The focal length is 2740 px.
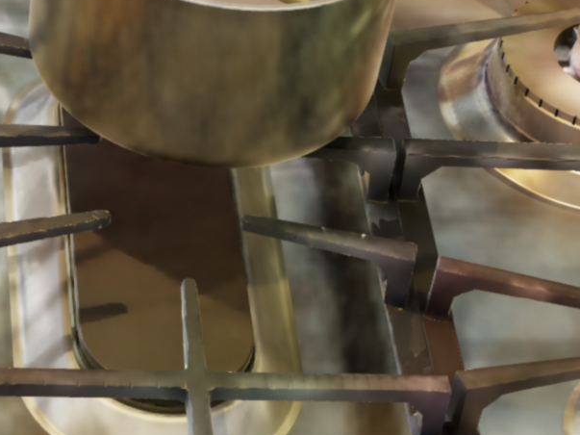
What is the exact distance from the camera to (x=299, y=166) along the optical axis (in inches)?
52.73

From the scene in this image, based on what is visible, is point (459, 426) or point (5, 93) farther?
point (5, 93)

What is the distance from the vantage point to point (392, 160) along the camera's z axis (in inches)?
48.88

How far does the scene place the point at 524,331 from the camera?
1276 mm

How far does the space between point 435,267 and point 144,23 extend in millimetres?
182

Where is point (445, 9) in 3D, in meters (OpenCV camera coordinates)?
(0.083, -0.110, 1.453)

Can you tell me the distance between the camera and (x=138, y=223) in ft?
4.11

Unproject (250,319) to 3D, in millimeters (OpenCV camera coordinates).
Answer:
(-17, 45, 1217)

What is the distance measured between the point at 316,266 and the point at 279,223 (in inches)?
3.91

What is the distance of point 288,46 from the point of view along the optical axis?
3.784ft

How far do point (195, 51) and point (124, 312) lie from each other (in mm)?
130

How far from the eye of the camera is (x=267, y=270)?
50.14 inches

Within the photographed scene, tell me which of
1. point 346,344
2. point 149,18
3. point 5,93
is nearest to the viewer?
point 149,18

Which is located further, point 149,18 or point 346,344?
point 346,344

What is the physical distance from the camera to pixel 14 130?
1212mm

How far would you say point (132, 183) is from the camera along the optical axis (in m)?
1.27

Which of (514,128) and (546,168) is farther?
(514,128)

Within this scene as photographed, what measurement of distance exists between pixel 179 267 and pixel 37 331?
0.07m

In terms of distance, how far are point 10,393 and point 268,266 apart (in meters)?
0.21

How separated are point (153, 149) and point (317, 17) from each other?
9.8 centimetres

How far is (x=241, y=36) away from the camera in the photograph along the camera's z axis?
1.14m

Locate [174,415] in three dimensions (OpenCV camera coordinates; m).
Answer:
(-0.050, 0.085, 1.184)

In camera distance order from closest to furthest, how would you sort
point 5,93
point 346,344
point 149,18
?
1. point 149,18
2. point 346,344
3. point 5,93
